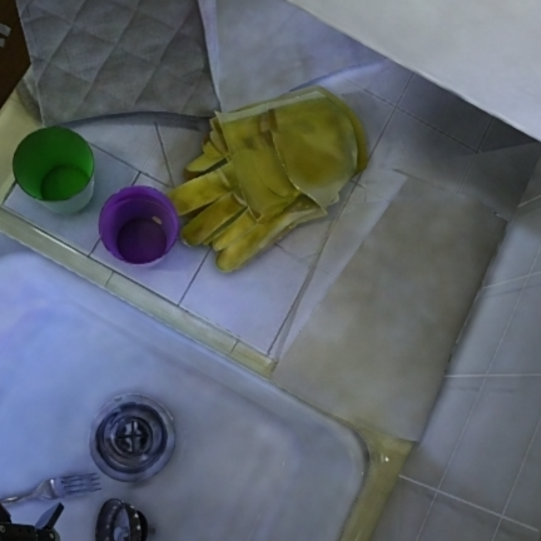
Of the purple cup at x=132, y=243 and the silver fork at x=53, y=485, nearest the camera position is the purple cup.
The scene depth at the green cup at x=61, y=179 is 66.8 cm.
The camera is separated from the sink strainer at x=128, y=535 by 76.0 cm.
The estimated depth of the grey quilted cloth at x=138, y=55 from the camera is 67.8 cm.
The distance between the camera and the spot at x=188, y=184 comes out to 65.2 cm.
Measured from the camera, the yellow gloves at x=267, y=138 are 66.9 cm away.
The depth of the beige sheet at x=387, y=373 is 69.2 cm.
